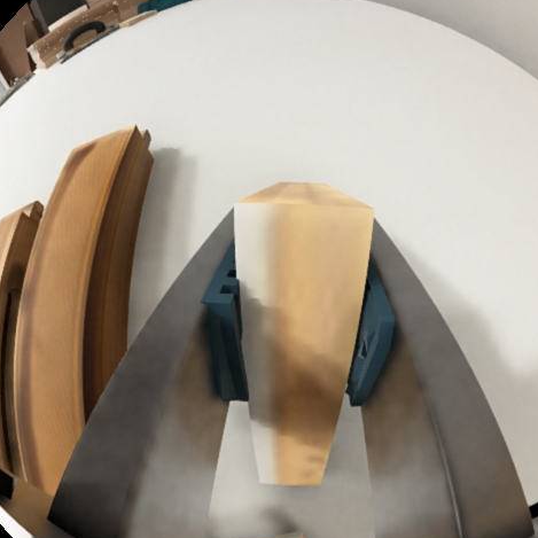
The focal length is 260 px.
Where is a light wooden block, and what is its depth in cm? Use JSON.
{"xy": [279, 265], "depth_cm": 3.6}
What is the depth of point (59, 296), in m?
0.069
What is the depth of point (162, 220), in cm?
11.2
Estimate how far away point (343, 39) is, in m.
0.208
